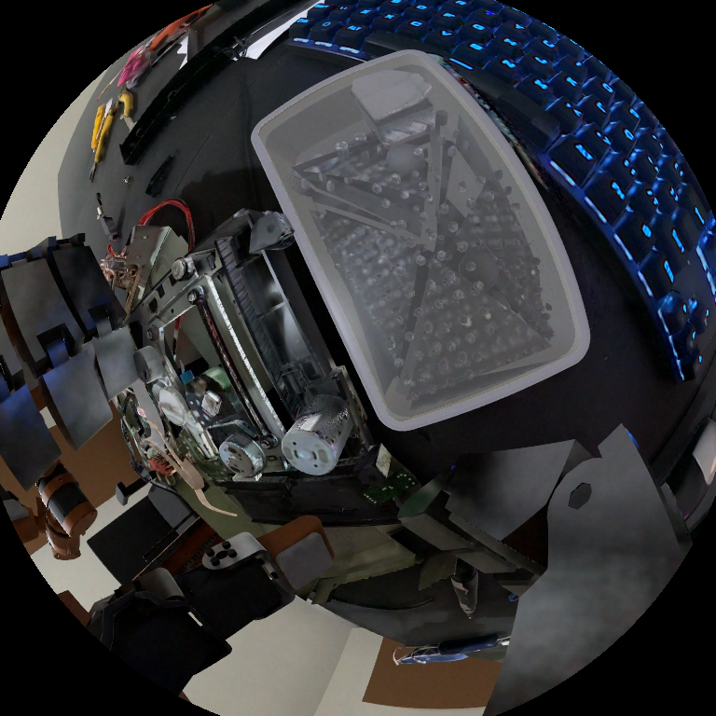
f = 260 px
Which one is deeper in the image, the mechanical assembly at (290, 460) or the small circuit board at (392, 489)?
[a] the mechanical assembly
[b] the small circuit board
b
Which one is deeper in the image, the point at (179, 323) or the translucent plastic case at (412, 250)?
[a] the translucent plastic case at (412, 250)
[b] the point at (179, 323)
b
Which one is deeper in the image, the point at (259, 378) or the point at (509, 402)?
[a] the point at (259, 378)
[b] the point at (509, 402)
a
Which one is deeper in the image, the point at (293, 598) or the point at (219, 209)?
[a] the point at (293, 598)
[b] the point at (219, 209)
b
Depth to the point at (524, 407), please.
[a] 6.7 centimeters
[b] 12.3 centimeters
b
How far back from the lens is the point at (496, 578)?
[a] 4.6 centimeters
[b] 12.8 centimeters
[c] 9.2 centimeters
[d] 6.5 centimeters
c
How far is the mechanical assembly at (290, 460) located from the small circuit board at (392, 489)?
[a] 8.3 centimeters
[b] 4.2 centimeters
[c] 5.9 centimeters
c
